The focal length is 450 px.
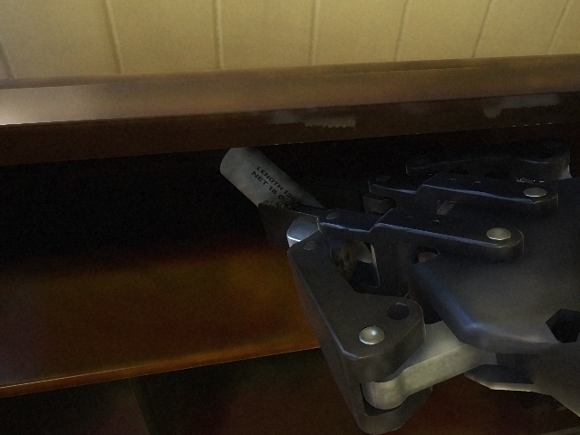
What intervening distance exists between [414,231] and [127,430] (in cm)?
24.5

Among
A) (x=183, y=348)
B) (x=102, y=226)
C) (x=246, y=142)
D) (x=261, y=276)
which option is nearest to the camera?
(x=246, y=142)

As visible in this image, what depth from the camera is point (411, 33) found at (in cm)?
12.7

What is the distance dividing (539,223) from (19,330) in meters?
0.197

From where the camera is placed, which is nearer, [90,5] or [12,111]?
[12,111]

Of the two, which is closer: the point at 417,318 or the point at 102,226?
the point at 417,318

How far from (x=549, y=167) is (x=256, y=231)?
0.449ft

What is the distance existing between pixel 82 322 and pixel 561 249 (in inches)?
6.99

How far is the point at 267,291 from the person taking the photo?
0.207 metres

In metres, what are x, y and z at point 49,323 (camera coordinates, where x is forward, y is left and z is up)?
(0.188, 0.101, -0.045)

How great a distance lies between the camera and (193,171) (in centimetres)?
27.5

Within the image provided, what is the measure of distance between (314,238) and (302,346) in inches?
2.41

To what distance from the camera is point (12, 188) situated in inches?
10.05

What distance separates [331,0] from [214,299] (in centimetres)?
13.0

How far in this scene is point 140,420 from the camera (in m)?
0.291

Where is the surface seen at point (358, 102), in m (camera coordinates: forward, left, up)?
(0.107, -0.016, 0.027)

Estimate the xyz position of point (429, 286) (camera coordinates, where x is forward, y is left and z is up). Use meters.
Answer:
(0.123, -0.038, -0.019)

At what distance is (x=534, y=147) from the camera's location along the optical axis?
0.170 m

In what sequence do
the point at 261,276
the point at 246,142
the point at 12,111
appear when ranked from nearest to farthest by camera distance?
the point at 12,111 → the point at 246,142 → the point at 261,276

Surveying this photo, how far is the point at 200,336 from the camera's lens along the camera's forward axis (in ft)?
0.613

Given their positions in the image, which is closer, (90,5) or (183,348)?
(90,5)

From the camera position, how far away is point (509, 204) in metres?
0.136

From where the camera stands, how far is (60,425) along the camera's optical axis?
0.286 metres
